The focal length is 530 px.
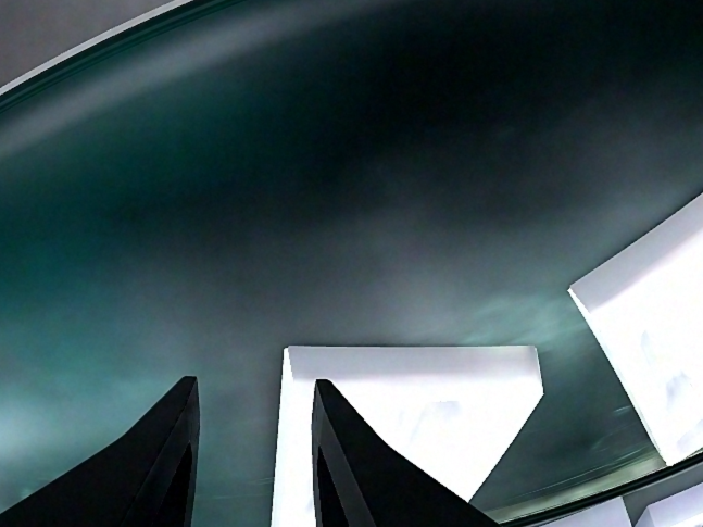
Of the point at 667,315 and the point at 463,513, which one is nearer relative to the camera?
the point at 463,513

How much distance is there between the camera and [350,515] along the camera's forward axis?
0.07m

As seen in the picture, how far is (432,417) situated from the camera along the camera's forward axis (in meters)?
0.21

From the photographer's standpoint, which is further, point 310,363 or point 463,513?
point 310,363

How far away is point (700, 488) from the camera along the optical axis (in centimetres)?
31.9

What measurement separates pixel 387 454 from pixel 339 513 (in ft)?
0.09

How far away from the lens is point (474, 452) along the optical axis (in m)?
0.21

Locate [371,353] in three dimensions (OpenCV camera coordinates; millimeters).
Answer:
(7, 32, 189)

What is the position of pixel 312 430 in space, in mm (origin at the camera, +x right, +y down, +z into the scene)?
(-8, 37, 114)

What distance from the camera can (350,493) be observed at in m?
0.07

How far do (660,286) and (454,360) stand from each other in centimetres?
7.9

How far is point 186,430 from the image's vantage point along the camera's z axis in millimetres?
91

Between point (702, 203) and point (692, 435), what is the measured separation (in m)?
0.18

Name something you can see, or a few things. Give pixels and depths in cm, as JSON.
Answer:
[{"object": "conveyor belt", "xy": [669, 485], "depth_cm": 30.8}, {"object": "open white box", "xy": [688, 515], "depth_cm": 30.8}]

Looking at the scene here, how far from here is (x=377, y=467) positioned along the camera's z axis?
7.2cm

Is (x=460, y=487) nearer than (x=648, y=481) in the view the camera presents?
Yes

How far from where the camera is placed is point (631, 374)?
7.39 inches
